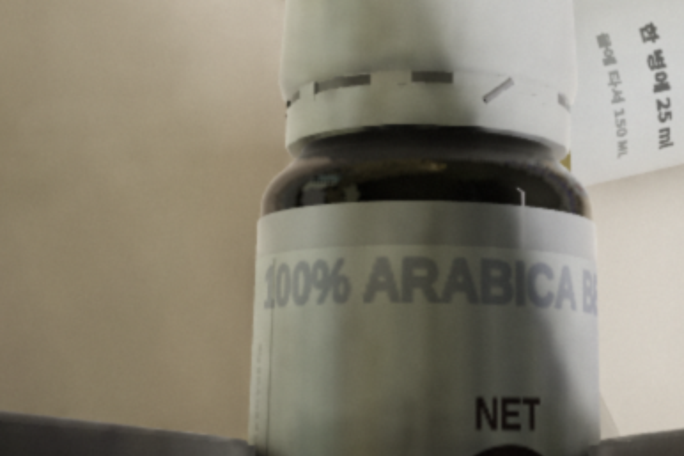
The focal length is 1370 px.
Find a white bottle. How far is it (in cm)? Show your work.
Position in the image: (449, 256)
Edges: (248, 423), (600, 427)
Size in pixels = √((600 − 248)² + (427 − 423)²) = 352 px
Actual size ≈ 2.3 cm
Distance = focal length × actual size ÷ size in pixels = 1370 × 2.3 ÷ 352 = 9.0 cm
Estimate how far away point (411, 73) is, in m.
0.091
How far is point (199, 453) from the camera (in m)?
0.070
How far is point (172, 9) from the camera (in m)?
0.170
